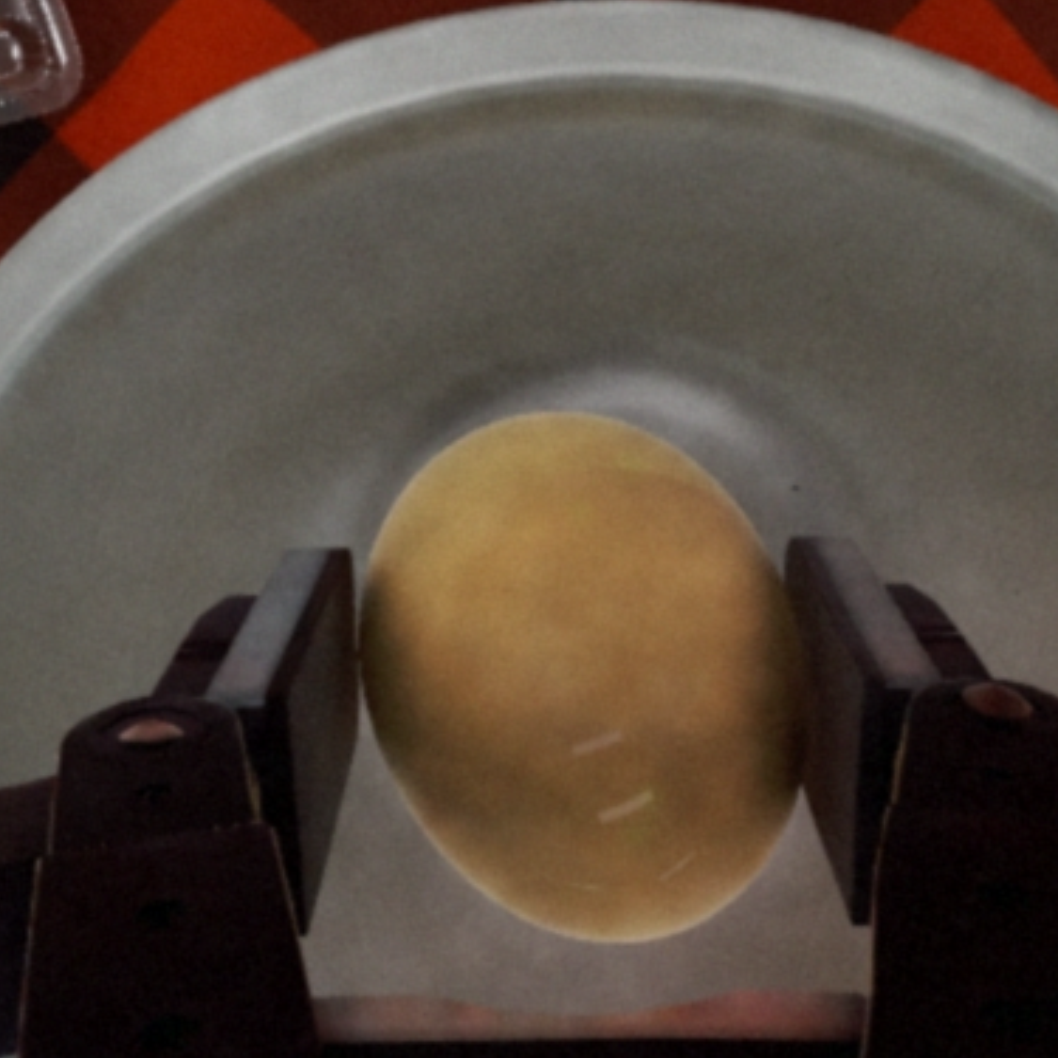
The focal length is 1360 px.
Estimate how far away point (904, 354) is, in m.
0.209
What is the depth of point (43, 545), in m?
0.184
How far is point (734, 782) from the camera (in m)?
0.114
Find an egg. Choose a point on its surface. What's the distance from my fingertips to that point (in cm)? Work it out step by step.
Where the fingertips would meet: pixel (568, 626), depth ≈ 14.6 cm
Egg: pixel (627, 797), depth ≈ 11.1 cm
Ahead = object depth − fingertip depth = 11.1 − 14.6 = -3.5 cm
Right of the fingertips ≈ 0.5 cm
Down from the fingertips ≈ 0.9 cm
Straight-line distance = √(ahead² + right² + down²) = √((-3.5)² + 0.5² + 0.9²) = 3.6 cm
